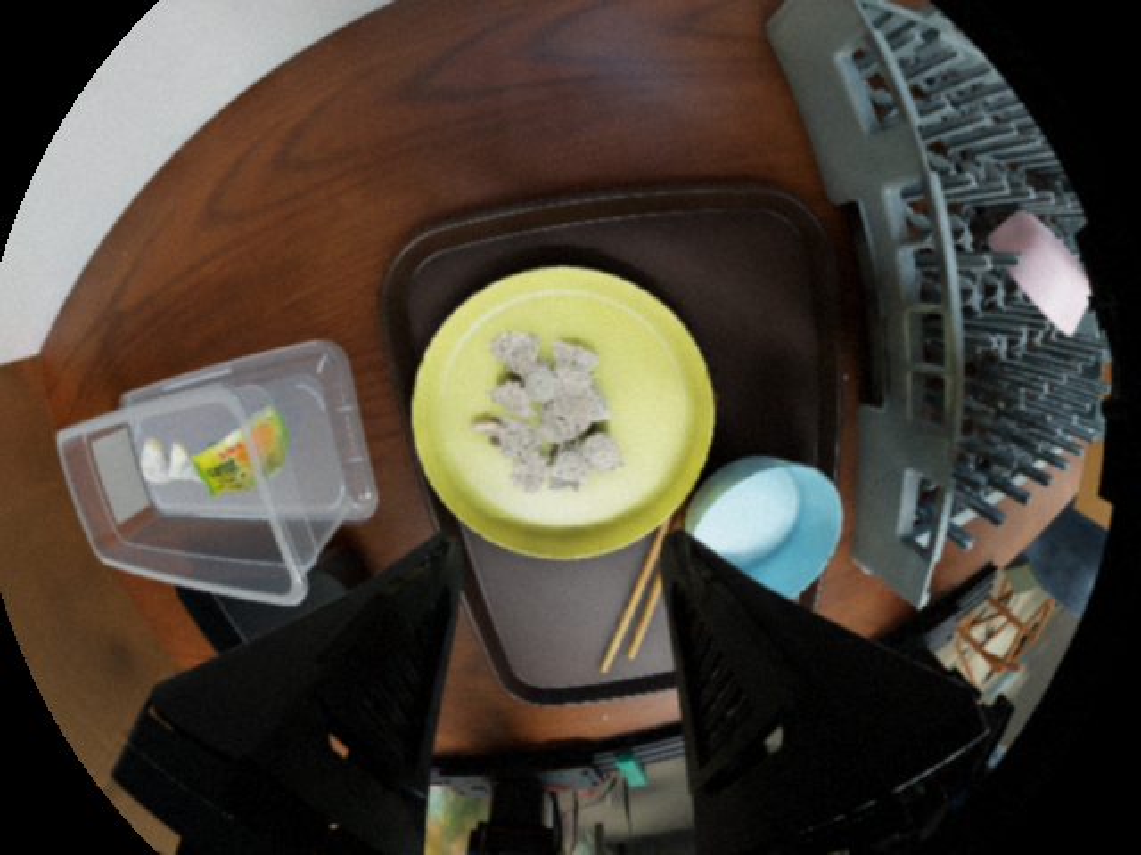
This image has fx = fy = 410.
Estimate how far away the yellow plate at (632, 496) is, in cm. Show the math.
Physical size ≈ 18.8 cm
Edges: (412, 413), (712, 413)
Size in pixels = 712 − 412 = 300 px
Depth = focal length × physical size / size in pixels = 410 × 18.8 / 300 = 25.7 cm
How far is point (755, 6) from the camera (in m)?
0.17
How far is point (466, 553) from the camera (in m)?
0.29
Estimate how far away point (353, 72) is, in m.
0.19
